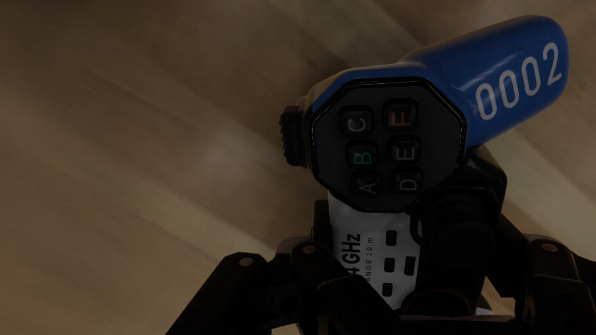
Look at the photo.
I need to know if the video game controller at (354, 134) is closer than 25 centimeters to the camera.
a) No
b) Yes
b)
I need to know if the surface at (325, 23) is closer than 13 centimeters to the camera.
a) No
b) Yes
a)
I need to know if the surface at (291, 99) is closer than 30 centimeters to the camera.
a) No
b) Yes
b)
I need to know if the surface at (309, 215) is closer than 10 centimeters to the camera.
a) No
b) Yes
a)
